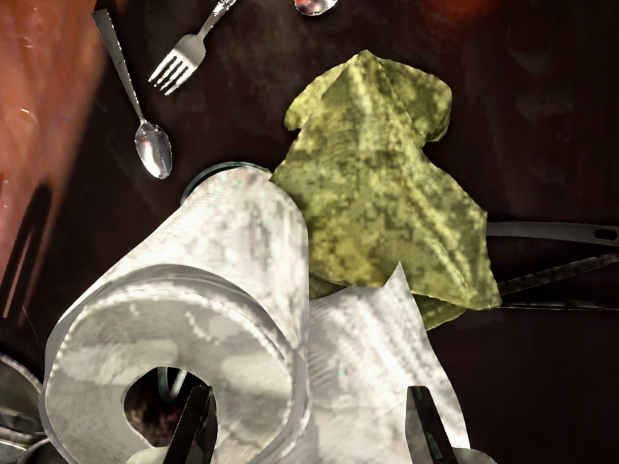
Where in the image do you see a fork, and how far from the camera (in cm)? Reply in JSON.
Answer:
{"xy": [189, 52], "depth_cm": 43.6}

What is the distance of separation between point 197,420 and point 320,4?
0.390 meters

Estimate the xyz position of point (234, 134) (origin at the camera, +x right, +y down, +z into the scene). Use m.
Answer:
(-0.075, -0.098, 0.462)

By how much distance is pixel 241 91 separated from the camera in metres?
0.450

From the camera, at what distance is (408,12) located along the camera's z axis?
0.428m

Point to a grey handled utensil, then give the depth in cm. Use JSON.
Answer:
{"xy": [565, 228], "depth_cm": 49.3}

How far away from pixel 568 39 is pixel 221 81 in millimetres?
336

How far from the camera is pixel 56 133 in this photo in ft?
1.513

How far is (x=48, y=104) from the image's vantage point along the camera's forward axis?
45.3cm

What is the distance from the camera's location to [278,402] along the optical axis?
0.219 metres

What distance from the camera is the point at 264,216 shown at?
329 millimetres

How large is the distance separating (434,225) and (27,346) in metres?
0.479

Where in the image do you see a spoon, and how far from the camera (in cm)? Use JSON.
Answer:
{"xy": [156, 157], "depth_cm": 46.3}

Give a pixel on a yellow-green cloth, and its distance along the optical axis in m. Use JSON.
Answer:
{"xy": [365, 147], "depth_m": 0.402}

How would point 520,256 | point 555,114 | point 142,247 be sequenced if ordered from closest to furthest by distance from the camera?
1. point 142,247
2. point 555,114
3. point 520,256

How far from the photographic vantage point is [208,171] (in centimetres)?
46.6

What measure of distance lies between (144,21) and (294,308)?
1.097 ft

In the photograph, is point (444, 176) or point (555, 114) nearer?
point (444, 176)

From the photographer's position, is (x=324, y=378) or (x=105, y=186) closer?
(x=324, y=378)

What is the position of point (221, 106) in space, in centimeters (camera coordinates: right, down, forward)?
(-8.7, -12.3, 45.4)

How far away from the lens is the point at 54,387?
213 mm
